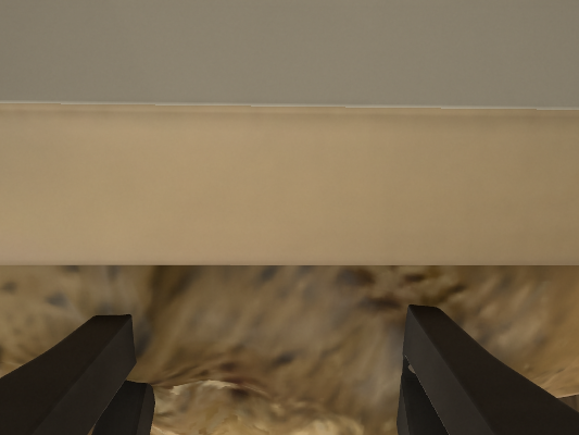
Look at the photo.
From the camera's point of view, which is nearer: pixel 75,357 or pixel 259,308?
Pixel 75,357.
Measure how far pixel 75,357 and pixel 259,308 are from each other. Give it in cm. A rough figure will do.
3 cm.
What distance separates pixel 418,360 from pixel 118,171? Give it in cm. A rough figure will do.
7 cm.
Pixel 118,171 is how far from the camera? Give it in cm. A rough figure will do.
4 cm.
